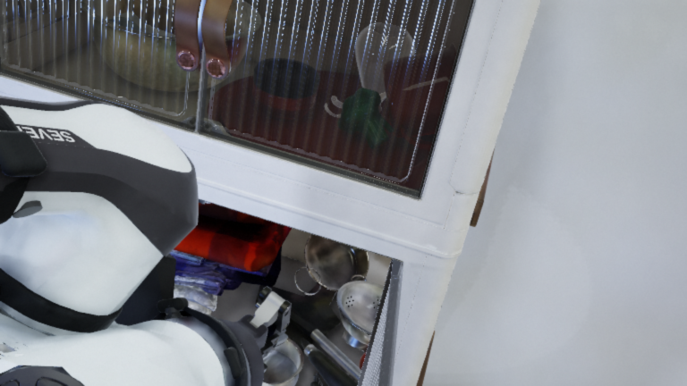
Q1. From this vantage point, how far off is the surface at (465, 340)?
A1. 45.5 in.

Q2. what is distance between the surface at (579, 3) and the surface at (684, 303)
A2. 17.1 in.

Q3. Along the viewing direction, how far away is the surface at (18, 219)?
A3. 14.7 in.

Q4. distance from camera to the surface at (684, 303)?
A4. 39.4 in.

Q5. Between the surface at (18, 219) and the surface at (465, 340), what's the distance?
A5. 35.0 in.

